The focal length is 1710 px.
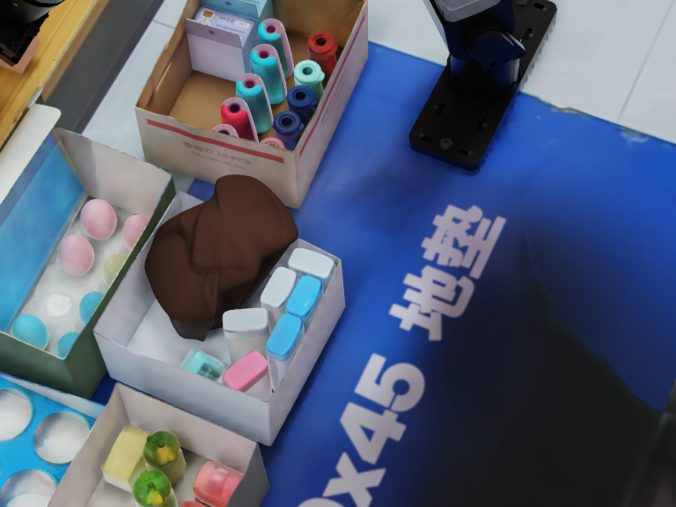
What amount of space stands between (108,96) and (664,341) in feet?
1.829

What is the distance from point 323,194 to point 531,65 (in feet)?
0.768

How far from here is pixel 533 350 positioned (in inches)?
56.72

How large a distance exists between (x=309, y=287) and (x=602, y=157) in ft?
1.053

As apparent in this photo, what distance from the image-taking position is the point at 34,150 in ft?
4.416

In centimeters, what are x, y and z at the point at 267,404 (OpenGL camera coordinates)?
(-5.6, -11.9, -134.0)

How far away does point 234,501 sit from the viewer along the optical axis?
51.84 inches

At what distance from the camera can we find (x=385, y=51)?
1603 mm

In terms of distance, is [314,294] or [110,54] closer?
[314,294]

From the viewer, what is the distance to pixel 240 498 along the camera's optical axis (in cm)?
132.8

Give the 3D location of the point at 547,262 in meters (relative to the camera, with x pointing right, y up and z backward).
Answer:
(0.182, -0.008, -1.483)

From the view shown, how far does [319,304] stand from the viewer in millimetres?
1377

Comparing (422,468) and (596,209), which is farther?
(596,209)

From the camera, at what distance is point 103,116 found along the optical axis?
5.182ft

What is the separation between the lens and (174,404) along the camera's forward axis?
4.676 ft

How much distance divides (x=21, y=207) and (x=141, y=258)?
0.114 metres
